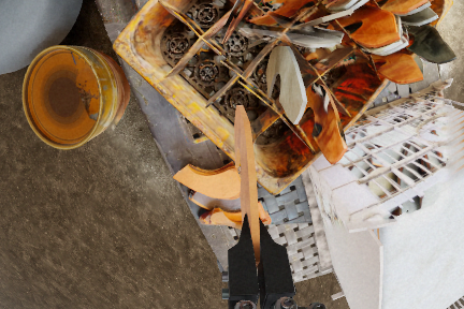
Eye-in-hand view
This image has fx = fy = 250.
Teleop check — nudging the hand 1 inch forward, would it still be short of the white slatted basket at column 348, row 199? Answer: yep
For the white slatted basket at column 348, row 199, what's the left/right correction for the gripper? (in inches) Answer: right 4.3 inches
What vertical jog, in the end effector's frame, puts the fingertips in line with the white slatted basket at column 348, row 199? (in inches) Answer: down 1.8 inches
